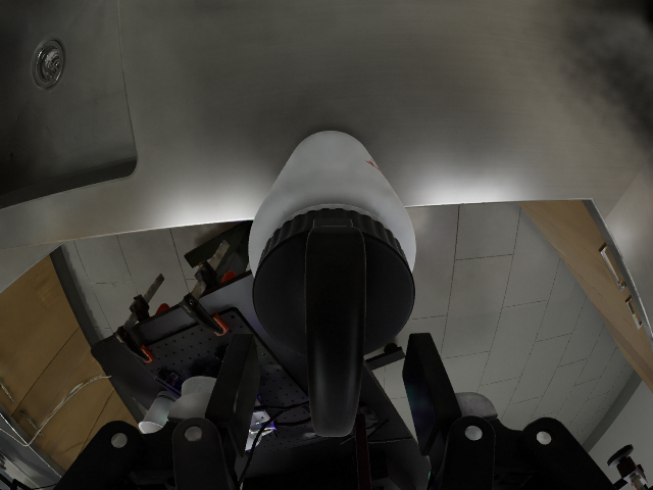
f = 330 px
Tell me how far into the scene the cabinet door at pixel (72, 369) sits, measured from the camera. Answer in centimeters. Relative to the camera, the cabinet door at pixel (72, 369) sits at a depth of 127.3 cm.
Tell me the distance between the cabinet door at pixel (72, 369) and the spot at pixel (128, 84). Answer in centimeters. The straight-line distance between the cabinet door at pixel (72, 369) and the spot at pixel (128, 84) is 168.3 cm.
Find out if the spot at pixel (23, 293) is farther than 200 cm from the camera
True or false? false
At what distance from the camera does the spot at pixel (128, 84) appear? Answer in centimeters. Relative to the camera, the spot at pixel (128, 84) sits at a depth of 30.0 cm.
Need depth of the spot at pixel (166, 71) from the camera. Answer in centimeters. The distance from the camera to the spot at pixel (166, 71) is 29.7 cm.
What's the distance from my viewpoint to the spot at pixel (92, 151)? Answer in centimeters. From where the picture was taken, the spot at pixel (92, 151) is about 57.1 cm away.
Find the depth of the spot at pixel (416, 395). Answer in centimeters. From where the picture was taken, the spot at pixel (416, 395) is about 9.2 cm away.
